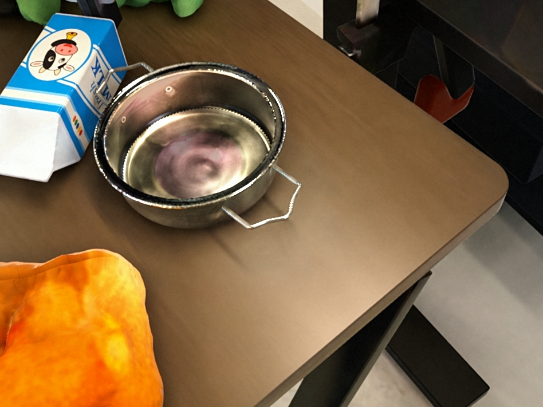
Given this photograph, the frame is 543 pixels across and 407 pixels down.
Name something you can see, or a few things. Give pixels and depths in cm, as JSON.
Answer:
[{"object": "steel pot", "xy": [205, 172], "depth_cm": 35.6}]

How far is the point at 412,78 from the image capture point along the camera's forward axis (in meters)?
1.118

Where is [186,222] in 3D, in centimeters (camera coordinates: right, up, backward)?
(-4.3, -1.0, -32.7)

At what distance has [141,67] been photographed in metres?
0.409

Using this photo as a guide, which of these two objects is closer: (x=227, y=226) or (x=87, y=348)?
(x=87, y=348)

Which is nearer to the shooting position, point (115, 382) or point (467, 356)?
point (115, 382)

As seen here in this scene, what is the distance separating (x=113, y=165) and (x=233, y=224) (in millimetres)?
71

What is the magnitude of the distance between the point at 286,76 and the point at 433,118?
9.2cm

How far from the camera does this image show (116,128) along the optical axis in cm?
35.2

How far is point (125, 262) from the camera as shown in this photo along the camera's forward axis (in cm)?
28.8

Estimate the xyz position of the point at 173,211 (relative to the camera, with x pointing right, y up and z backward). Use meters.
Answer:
(-0.048, -0.004, -0.319)

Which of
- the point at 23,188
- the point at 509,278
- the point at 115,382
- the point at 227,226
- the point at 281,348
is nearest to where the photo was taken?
the point at 115,382

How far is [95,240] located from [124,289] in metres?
0.067

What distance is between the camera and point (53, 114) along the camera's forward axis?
336 mm

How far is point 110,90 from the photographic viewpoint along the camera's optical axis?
15.25 inches

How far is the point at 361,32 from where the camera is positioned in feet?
1.506

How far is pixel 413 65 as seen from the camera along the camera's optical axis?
3.602ft

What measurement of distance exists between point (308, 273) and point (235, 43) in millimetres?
174
